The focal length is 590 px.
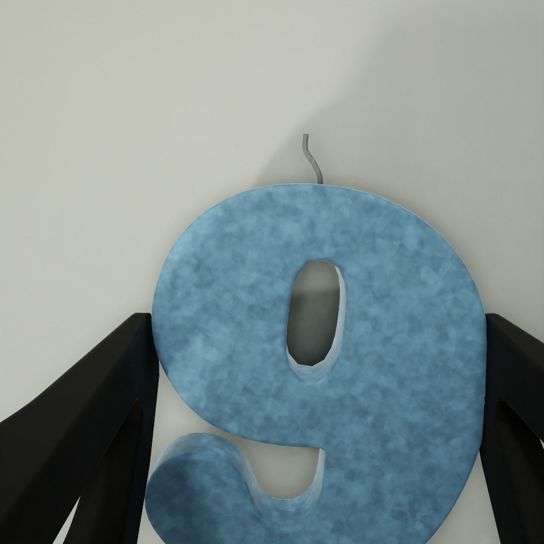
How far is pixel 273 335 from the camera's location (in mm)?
98

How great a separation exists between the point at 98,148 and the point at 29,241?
0.025m

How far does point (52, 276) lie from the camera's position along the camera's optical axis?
5.06 inches

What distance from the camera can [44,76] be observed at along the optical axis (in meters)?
0.124

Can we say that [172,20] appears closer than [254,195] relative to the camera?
No

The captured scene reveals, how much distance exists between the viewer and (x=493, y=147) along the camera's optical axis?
124 mm

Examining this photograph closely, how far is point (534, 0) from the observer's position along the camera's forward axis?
0.121m

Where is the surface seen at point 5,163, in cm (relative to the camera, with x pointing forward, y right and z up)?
(12.6, -5.7, 2.3)

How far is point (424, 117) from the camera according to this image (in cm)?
12.4

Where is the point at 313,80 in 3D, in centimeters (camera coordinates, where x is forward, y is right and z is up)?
(12.3, 0.9, 4.0)

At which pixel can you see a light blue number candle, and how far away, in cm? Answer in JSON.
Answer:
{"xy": [229, 263], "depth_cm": 9.6}

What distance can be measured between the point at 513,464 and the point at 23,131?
0.113m

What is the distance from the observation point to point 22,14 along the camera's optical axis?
0.123 m

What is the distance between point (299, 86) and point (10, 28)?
61 millimetres

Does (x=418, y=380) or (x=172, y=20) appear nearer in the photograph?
(x=418, y=380)

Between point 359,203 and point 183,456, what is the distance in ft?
0.169

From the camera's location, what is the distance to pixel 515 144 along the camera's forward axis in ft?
0.407
